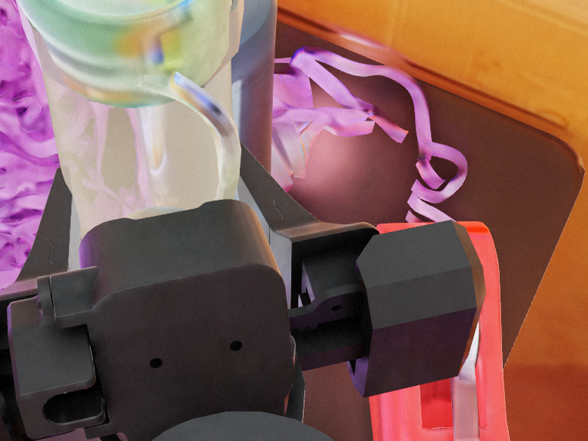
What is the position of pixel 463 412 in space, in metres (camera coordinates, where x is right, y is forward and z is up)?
(0.077, 0.480, -0.088)

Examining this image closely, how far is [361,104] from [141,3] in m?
0.349

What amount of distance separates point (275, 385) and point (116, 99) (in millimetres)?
89

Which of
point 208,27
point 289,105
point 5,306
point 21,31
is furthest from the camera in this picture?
point 21,31

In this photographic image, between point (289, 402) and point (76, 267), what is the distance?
104mm

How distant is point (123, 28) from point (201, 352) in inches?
3.26

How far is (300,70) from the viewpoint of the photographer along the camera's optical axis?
0.634m

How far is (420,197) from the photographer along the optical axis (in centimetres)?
57.5

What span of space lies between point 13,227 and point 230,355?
333mm

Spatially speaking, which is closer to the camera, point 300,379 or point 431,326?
point 300,379

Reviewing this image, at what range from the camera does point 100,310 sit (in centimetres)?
24.8

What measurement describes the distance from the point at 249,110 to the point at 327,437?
11.24 inches

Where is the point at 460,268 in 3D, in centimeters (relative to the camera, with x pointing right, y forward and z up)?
(5.0, 31.7, -1.4)

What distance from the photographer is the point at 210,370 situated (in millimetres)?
266

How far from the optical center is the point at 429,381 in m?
0.352

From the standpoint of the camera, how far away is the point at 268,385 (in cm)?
27.3

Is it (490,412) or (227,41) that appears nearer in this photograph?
(227,41)

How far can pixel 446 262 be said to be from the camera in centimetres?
31.9

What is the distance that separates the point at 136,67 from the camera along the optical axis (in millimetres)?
276

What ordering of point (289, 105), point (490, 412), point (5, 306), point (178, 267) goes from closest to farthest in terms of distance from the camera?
point (178, 267) → point (5, 306) → point (490, 412) → point (289, 105)

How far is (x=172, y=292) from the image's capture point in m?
0.250

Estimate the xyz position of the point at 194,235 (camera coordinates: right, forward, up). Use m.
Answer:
(-0.025, 0.263, -0.004)

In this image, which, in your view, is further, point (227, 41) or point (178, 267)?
point (227, 41)
